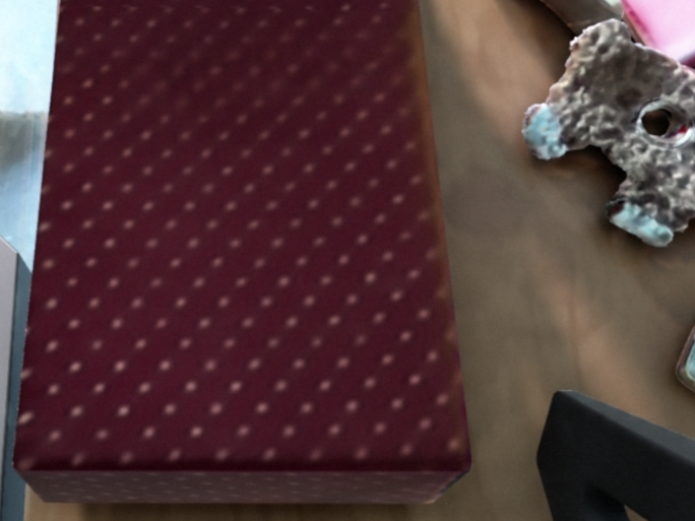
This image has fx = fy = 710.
point-to-point distance the spot at (591,4)–the maroon dotted box lid at (170,178): 11.7 cm.
point-to-point distance the spot at (671,308)–the spot at (209,457): 11.1 cm.
point-to-point distance the spot at (532,164)–the spot at (210,320): 9.7 cm.
